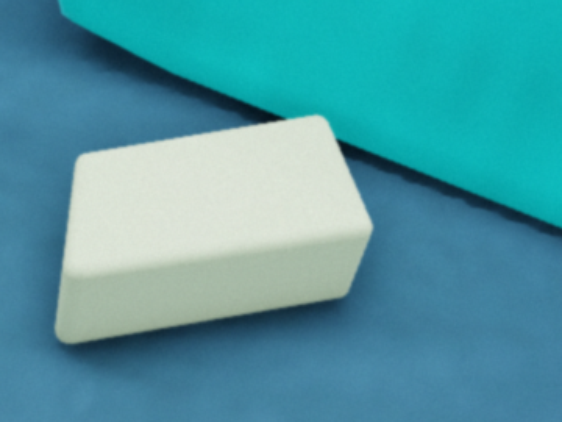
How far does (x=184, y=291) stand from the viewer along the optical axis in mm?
150

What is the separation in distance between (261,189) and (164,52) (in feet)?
0.150

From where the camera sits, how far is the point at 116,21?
19.0cm

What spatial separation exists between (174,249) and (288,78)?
0.175 ft

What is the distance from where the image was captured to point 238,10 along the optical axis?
0.607 feet

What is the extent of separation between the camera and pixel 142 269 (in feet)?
0.470

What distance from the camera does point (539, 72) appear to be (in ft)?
0.582

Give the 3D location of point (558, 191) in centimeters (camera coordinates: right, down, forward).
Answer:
(4.6, -0.3, 18.5)

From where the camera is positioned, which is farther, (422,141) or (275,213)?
(422,141)

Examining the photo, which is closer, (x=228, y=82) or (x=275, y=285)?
(x=275, y=285)

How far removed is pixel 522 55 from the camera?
0.177 m

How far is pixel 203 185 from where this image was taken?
15.5cm

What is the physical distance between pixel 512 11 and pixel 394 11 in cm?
1.9

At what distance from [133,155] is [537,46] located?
0.221 ft

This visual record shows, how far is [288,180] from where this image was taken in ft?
0.524

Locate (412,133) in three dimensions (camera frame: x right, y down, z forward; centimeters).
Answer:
(2.2, -1.3, 18.7)
